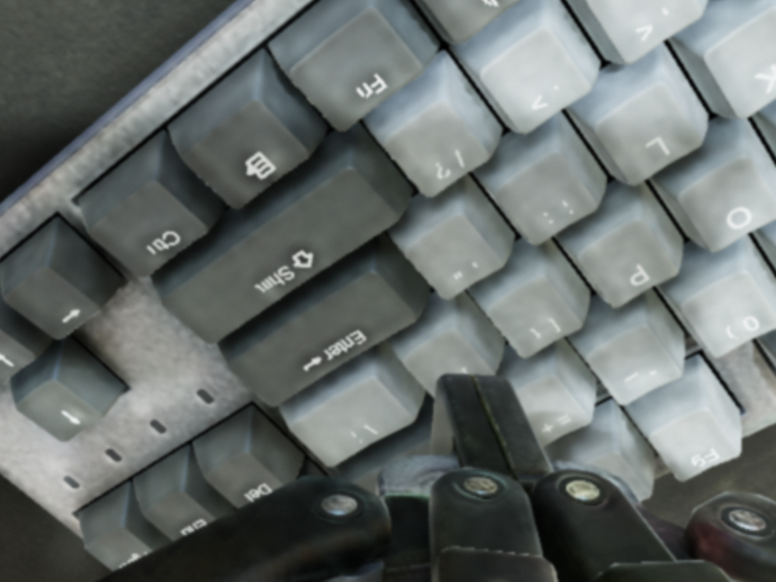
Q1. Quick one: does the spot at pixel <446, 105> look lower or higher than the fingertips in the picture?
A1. higher

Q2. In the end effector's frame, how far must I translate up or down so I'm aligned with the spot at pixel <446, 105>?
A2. 5.1 cm up

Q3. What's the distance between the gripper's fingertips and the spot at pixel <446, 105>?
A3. approximately 5.3 cm

